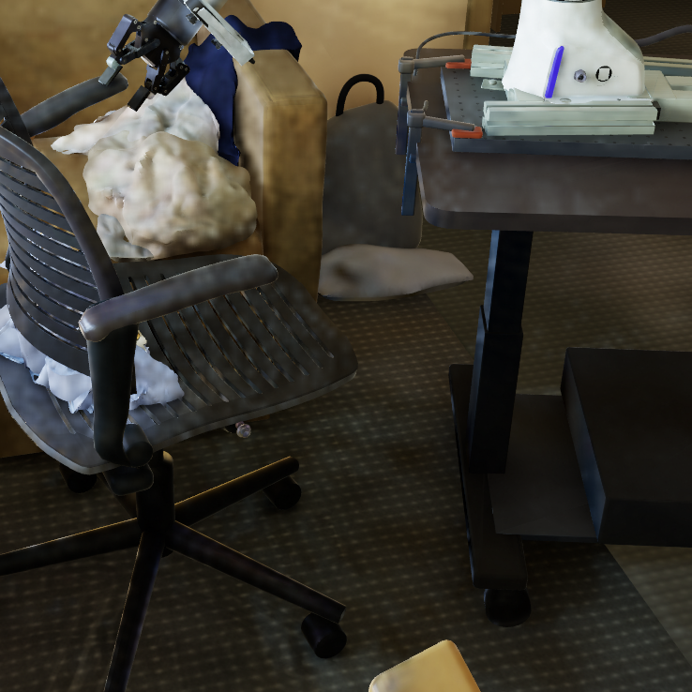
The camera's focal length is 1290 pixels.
d_depth(the crumpled clothes at pixel (175, 209), the black chair at pixel (82, 446)):
0.46 meters
d_depth(pixel (337, 294), pixel (519, 155)):
1.11 meters
d_depth(pixel (344, 538), pixel (124, 660)):
0.40 meters
d_depth(pixel (375, 459), pixel (393, 653)):
0.41 meters
sensor-to-pixel (44, 49) distance:
2.48 meters
direct distance the black chair at pixel (82, 446)–pixel (337, 294):
1.31 meters
Distance (the crumpled clothes at pixel (175, 209), pixel (519, 155)):
0.61 meters
pixel (393, 653) → pixel (124, 660) length:
0.43 meters
